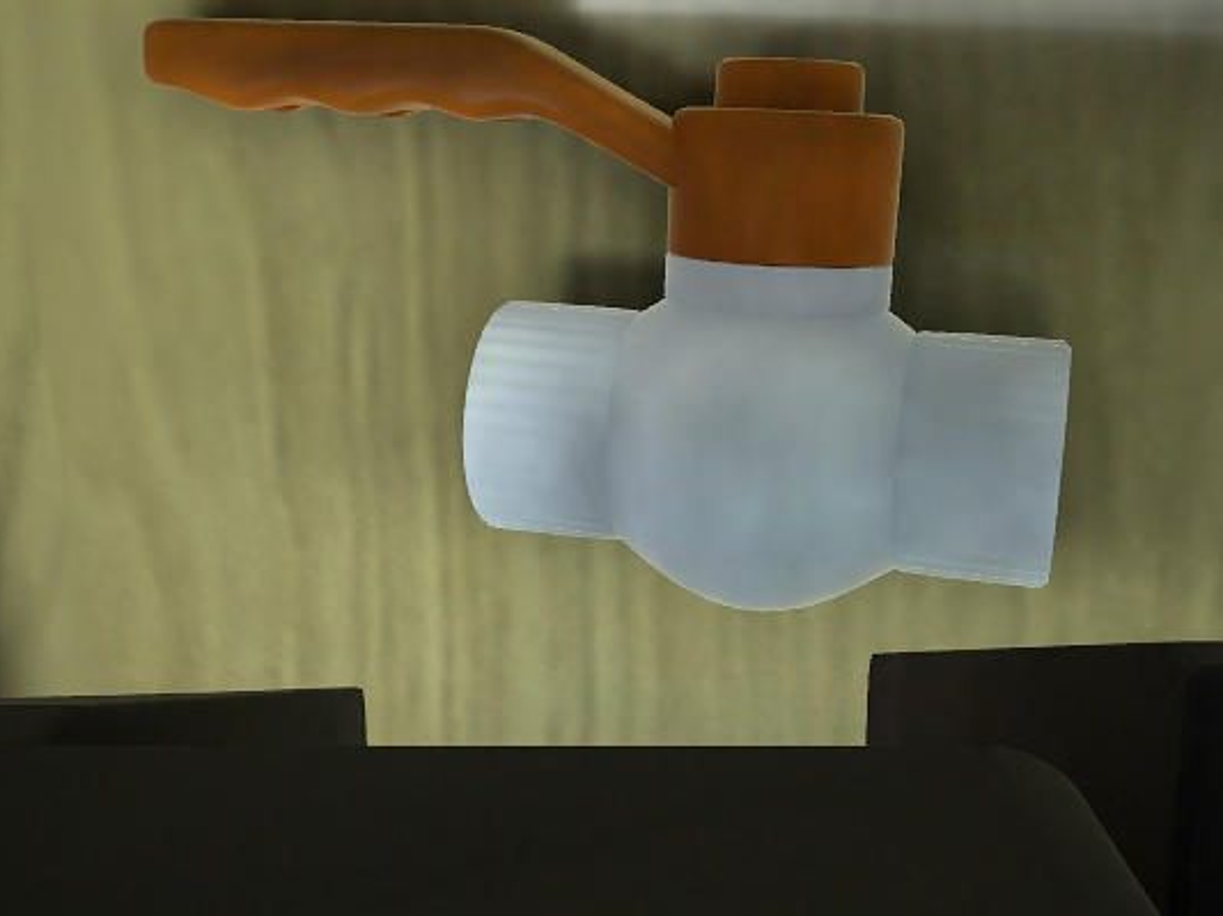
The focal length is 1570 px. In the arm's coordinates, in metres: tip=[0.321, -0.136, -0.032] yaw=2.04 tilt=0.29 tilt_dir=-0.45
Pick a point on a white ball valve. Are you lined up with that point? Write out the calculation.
White ball valve: pixel (735, 439)
Going straight down, the gripper lands at: (683, 577)
Gap right in the picture ≈ 0.006 m
Gap up in the picture ≈ 0.021 m
Picture right, in the arm's axes = (cos(yaw), sin(yaw)) = (cos(2.04), sin(2.04)) = (-0.452, 0.892)
Picture up, in the arm's axes = (-sin(yaw), cos(yaw)) = (-0.892, -0.452)
Move = gap right × picture right + gap up × picture up = 0.006 × (-0.452, 0.892) + 0.021 × (-0.892, -0.452) = (-0.021, -0.004) m
New position = tip + move = (0.321, -0.136) + (-0.021, -0.004) = (0.300, -0.140) m
Length of the move = √((-0.021)² + (-0.004)²) = 0.021 m
Lined up (within 0.02 m)? 0.021 ≥ 0.02, so no
